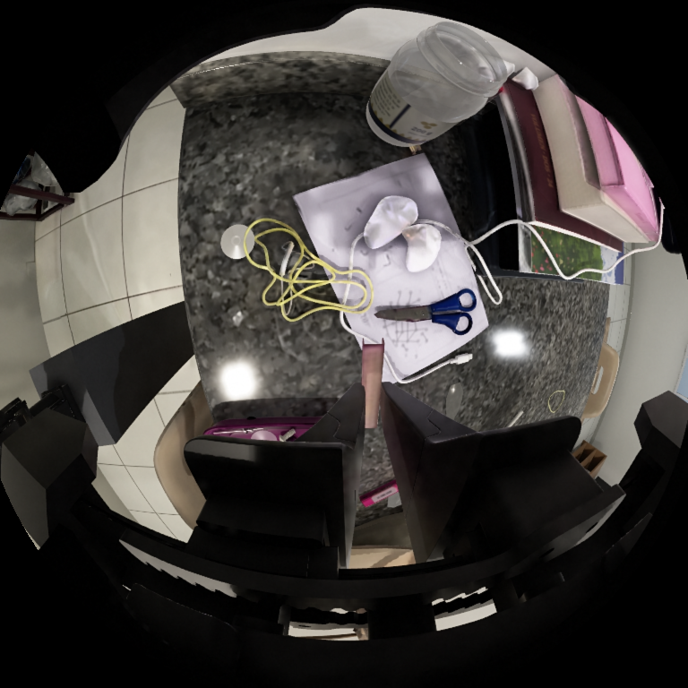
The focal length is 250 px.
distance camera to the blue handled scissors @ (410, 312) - 25.0 cm.
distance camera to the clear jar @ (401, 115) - 14.1 cm.
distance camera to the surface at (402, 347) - 26.5 cm.
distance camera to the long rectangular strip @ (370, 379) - 10.0 cm.
